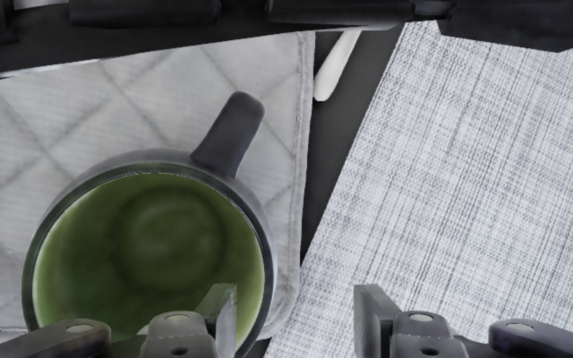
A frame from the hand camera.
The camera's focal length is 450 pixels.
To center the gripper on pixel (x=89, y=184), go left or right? left
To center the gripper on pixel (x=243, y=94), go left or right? left
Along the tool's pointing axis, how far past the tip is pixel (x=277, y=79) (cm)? 13.9 cm
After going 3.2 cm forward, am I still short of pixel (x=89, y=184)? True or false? false
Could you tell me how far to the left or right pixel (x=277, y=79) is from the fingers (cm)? left: 0.8 cm
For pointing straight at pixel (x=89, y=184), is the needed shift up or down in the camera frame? up
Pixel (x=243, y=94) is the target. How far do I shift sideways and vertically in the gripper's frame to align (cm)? left: 2.2 cm and up: 8.0 cm
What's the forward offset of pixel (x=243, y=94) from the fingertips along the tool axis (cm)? 5.8 cm
